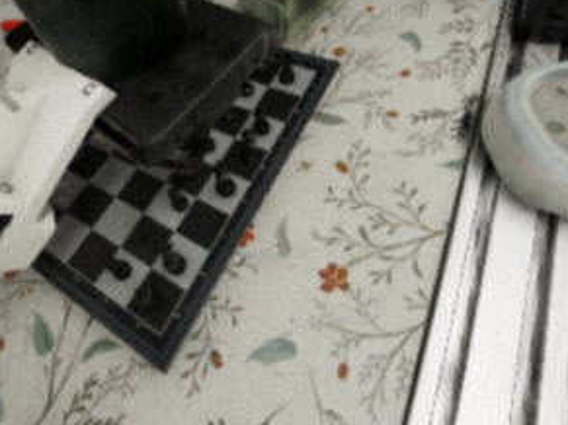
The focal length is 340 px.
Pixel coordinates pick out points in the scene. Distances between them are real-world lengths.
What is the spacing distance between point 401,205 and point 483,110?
10.3cm

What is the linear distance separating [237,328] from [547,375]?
0.155 metres

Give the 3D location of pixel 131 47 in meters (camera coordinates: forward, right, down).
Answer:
(0.099, -0.051, -0.055)

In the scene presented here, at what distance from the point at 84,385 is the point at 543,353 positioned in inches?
9.95

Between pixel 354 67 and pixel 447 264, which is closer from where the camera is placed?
pixel 447 264

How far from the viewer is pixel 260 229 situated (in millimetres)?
247

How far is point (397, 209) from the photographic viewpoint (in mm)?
255

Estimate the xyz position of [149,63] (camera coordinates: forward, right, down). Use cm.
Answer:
(10.8, -4.8, -5.3)

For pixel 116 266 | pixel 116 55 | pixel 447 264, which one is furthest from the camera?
pixel 447 264

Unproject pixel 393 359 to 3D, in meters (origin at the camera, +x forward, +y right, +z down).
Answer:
(0.222, 0.052, 0.077)

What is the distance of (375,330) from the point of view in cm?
22.7

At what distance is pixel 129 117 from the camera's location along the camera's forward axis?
102mm

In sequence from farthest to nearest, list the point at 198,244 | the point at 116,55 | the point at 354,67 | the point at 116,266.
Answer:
the point at 354,67 → the point at 198,244 → the point at 116,266 → the point at 116,55

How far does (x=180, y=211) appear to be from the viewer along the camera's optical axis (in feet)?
0.735

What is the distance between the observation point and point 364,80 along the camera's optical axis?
0.296 m

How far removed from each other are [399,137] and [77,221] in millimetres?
243

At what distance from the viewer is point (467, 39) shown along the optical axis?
0.312 metres

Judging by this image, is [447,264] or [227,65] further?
[447,264]

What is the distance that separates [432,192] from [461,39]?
148mm

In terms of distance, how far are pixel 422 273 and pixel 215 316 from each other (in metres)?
0.127

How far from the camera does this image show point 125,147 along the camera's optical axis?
118mm

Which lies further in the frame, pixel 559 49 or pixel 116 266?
pixel 559 49

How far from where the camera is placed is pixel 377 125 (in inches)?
11.01
